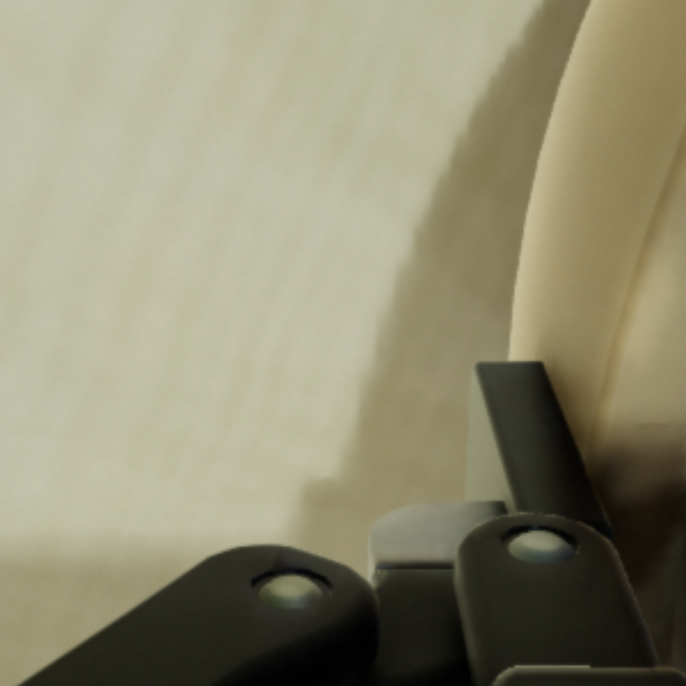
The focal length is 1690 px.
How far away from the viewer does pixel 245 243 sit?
0.262m

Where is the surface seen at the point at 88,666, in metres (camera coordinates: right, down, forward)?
(-0.016, 0.020, 0.107)

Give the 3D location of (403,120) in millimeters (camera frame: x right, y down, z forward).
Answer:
(9, -35, 261)

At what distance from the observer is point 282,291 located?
0.267m

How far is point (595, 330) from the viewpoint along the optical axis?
14.5cm

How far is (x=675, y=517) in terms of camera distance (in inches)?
5.62

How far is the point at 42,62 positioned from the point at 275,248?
0.047 m

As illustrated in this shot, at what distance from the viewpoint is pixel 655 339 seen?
0.445 ft

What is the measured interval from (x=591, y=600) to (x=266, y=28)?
0.495 feet

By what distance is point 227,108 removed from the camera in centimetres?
25.3

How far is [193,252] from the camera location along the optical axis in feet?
0.855

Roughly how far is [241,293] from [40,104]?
0.044 metres

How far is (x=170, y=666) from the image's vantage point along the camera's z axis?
0.108m

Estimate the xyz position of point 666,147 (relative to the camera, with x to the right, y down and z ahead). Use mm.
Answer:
(26, -16, 137)

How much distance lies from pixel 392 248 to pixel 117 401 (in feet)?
0.163

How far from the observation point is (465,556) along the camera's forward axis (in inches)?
4.82
